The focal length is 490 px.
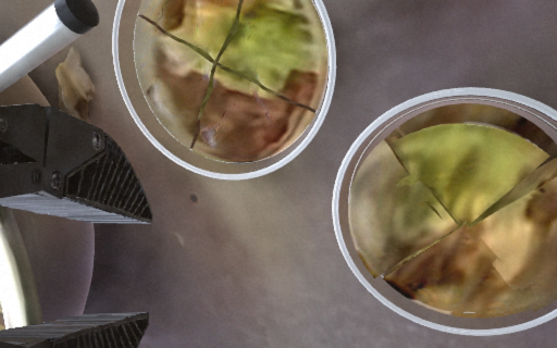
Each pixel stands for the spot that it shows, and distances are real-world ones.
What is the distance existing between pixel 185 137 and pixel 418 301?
18.3 cm

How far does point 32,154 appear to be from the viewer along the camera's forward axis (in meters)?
0.125

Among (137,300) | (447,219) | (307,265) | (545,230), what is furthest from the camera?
(137,300)

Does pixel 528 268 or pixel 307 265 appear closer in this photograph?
pixel 528 268

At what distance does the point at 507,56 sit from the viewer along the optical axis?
1.022ft

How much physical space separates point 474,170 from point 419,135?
3.5 centimetres

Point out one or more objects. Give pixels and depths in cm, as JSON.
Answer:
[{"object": "filled clear container", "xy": [410, 306], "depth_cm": 30.0}, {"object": "food portion", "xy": [236, 97], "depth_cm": 30.2}, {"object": "steel ladle", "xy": [48, 35], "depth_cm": 21.7}]

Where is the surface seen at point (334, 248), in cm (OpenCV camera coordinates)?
(4.6, 6.1, 39.9)

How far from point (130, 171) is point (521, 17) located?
25.8 centimetres

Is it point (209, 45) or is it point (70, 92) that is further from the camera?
point (70, 92)

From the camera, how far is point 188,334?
0.487 metres

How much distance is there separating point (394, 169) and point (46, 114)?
0.634 ft

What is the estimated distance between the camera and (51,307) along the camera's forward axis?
0.373 m

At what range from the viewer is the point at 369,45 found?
1.111 ft

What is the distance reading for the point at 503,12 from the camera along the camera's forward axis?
305 mm

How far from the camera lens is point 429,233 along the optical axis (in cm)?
28.8

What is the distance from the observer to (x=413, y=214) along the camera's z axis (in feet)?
0.956

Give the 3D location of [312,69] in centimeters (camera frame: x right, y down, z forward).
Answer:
(2.0, -6.0, 27.8)
